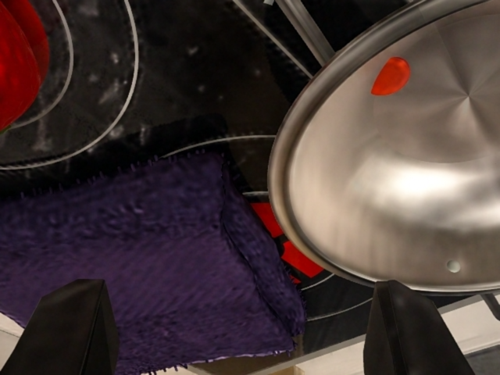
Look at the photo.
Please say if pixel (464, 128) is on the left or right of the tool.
right
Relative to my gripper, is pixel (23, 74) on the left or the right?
left
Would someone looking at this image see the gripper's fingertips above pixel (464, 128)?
No
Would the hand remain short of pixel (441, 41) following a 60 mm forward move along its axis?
No
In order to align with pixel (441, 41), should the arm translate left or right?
right
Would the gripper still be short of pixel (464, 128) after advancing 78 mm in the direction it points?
No
